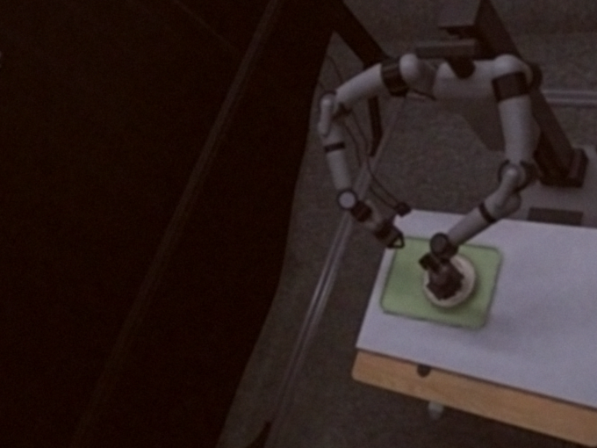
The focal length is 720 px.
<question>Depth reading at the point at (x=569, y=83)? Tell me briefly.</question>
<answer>About 298 centimetres from the camera.</answer>
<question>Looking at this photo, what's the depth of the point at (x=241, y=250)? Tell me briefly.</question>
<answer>I'd say 314 centimetres.</answer>
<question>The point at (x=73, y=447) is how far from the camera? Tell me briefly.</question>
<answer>I'd estimate 238 centimetres.</answer>
